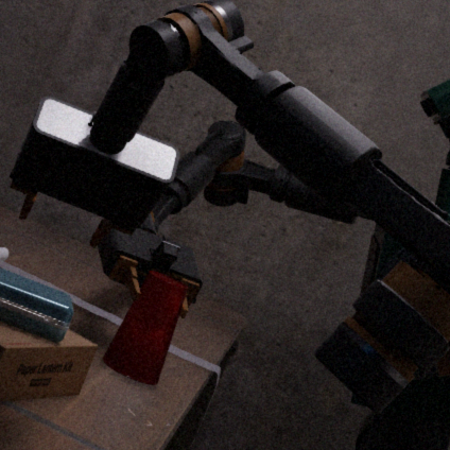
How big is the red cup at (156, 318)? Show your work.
Real size: about 14.7 cm
Edges: (127, 376), (176, 279)
Size in the image = sqrt((176 - 127)^2 + (376 - 279)^2) = 109 px
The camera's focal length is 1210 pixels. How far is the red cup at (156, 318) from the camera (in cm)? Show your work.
Depth = focal length * real size / size in the image = 1210 * 14.7 / 109 = 163.2 cm
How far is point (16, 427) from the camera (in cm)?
123.0
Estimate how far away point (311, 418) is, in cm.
244.9
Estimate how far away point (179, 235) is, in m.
2.523
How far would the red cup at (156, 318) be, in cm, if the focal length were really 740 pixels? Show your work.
Depth = focal length * real size / size in the image = 740 * 14.7 / 109 = 99.8 cm
